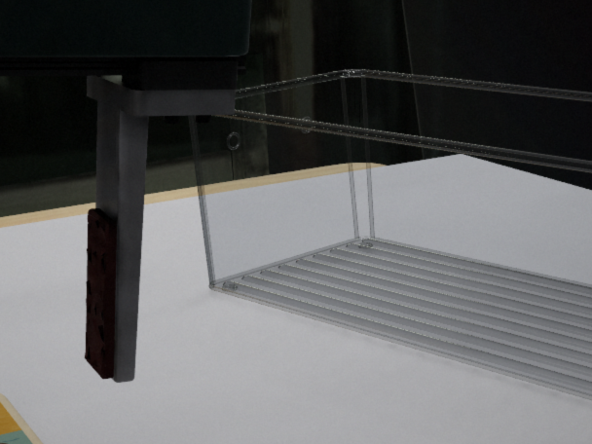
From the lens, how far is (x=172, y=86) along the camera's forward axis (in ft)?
1.053

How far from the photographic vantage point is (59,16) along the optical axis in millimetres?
303

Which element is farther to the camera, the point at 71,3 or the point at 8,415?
the point at 8,415

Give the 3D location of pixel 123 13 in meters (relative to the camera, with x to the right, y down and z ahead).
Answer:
(-0.039, -0.047, 0.309)

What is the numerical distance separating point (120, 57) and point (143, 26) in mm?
11

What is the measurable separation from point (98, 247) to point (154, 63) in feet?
0.166

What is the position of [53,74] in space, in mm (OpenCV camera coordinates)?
(-55, -33, 313)

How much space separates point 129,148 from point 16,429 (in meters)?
0.099

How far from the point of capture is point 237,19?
322mm

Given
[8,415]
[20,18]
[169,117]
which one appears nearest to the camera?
[20,18]

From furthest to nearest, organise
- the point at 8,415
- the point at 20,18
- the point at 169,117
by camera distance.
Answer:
the point at 8,415
the point at 169,117
the point at 20,18

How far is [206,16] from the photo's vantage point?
0.318 metres

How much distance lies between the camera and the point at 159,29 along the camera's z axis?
0.314m

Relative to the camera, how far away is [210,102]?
1.070 feet

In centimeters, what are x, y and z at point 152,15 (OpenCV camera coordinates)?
(-3.2, -4.7, 31.2)

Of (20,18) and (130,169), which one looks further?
(130,169)

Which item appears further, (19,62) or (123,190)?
(123,190)

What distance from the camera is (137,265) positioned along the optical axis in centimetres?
33.7

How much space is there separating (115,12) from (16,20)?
0.023 meters

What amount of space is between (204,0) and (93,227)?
0.214ft

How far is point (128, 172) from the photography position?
33.1 centimetres

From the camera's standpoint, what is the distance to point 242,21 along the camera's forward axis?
32.3 cm
